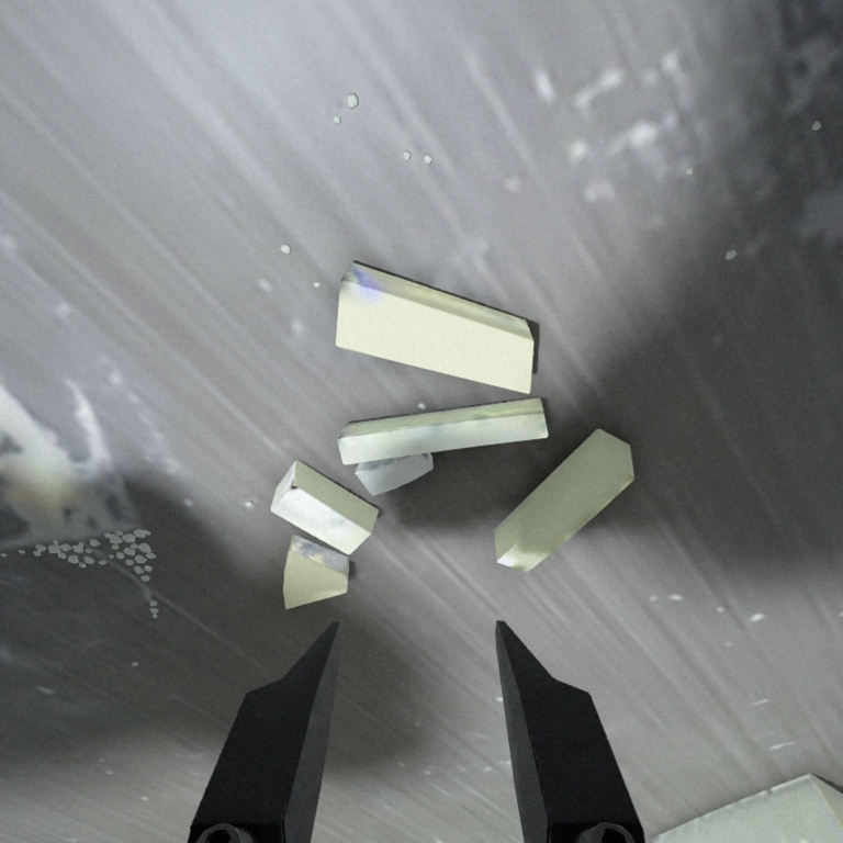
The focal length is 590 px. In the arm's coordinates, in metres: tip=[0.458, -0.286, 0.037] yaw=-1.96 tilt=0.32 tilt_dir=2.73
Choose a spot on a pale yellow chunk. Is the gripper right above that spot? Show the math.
Pale yellow chunk: pixel (327, 566)
Spot straight below the gripper: (419, 493)
Gap right in the picture ≈ -0.029 m
Gap up in the picture ≈ -0.025 m
Picture right, in the arm's axes = (cos(yaw), sin(yaw)) = (cos(-1.96), sin(-1.96)) = (-0.379, -0.925)
Picture up, in the arm's axes = (-sin(yaw), cos(yaw)) = (0.925, -0.379)
Move = gap right · picture right + gap up · picture up = -0.029 · (-0.379, -0.925) + (-0.025) · (0.925, -0.379) = (-0.012, 0.036) m
Target = tip + move = (0.458, -0.286) + (-0.012, 0.036) = (0.446, -0.250) m
Length of the move = √((-0.012)² + 0.036²) = 0.038 m
Lined up (within 0.02 m)? 0.038 ≥ 0.02, so no
